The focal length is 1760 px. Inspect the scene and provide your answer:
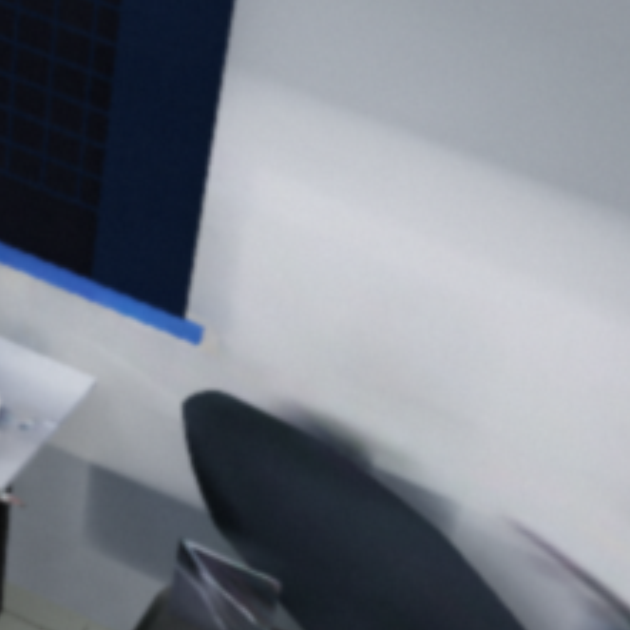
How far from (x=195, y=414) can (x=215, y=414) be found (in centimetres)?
4.1

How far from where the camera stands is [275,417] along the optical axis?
319.4 cm

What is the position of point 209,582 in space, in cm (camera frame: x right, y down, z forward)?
(-19.9, 50.5, 329.5)

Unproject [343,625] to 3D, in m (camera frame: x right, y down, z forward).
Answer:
(0.055, 0.597, 3.359)

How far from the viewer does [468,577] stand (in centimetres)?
321.0

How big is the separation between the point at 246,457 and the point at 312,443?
139mm

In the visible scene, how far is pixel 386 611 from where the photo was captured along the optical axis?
330.5 cm

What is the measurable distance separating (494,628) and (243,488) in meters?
0.533

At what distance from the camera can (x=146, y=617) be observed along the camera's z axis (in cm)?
339.0

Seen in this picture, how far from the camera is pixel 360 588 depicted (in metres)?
3.303

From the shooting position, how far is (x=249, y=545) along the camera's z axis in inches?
132.19

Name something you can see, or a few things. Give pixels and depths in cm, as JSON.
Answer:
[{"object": "black panel", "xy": [255, 466], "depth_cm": 325.2}]

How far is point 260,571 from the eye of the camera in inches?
132.95

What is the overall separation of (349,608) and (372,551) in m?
0.151

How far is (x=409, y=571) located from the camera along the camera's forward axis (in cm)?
324.7
